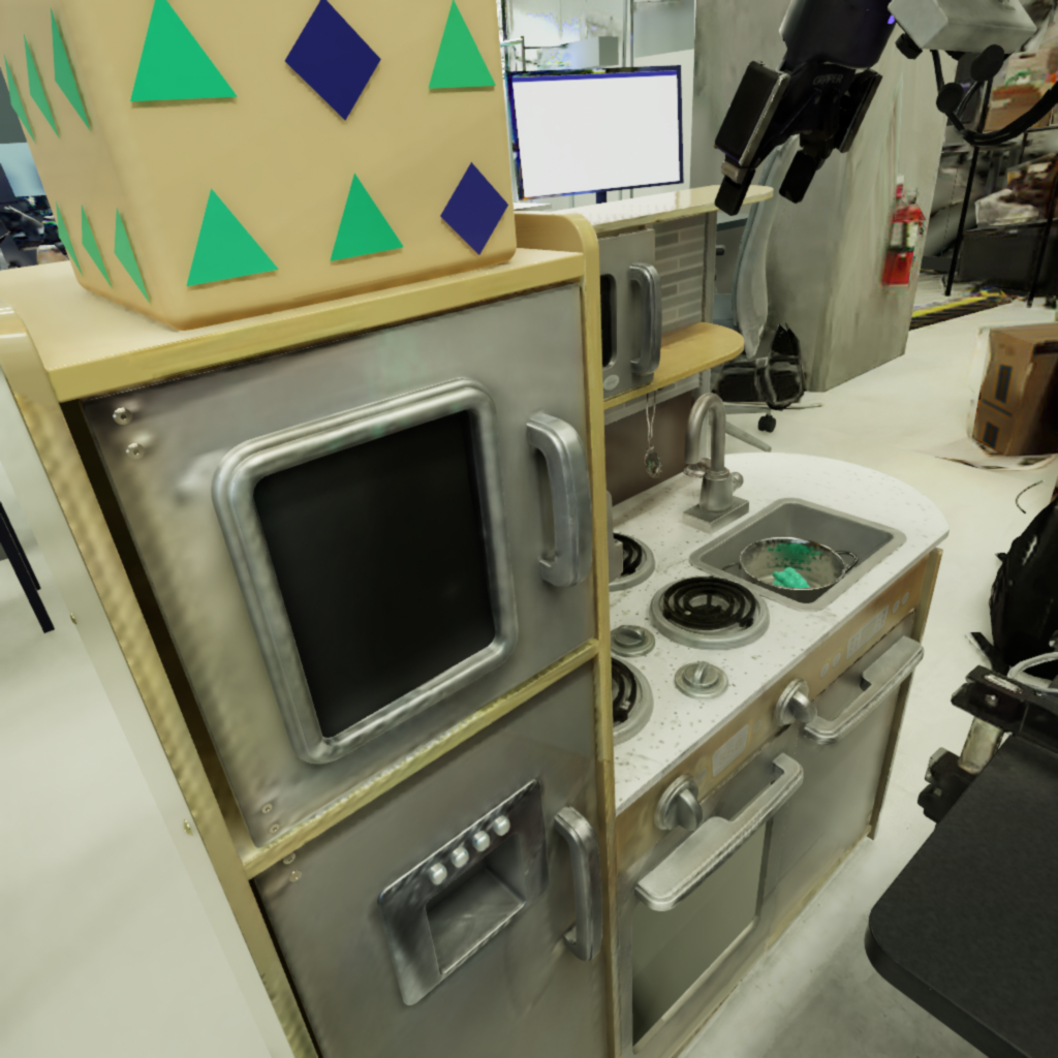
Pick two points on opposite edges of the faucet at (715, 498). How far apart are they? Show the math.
Physical size ≈ 8.9 cm
Edge pixels: (682, 519), (735, 486)
Size in pixels = √((735 - 682)² + (519 - 486)²) = 62 px
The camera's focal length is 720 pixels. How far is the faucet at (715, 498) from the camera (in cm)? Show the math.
Distance = focal length × physical size / size in pixels = 720 × 8.9 / 62 = 103.4 cm
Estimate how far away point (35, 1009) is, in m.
1.057
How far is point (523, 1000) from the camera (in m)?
0.618
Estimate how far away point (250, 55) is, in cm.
26.7
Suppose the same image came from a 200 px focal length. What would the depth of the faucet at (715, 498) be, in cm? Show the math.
Distance = focal length × physical size / size in pixels = 200 × 8.9 / 62 = 28.7 cm
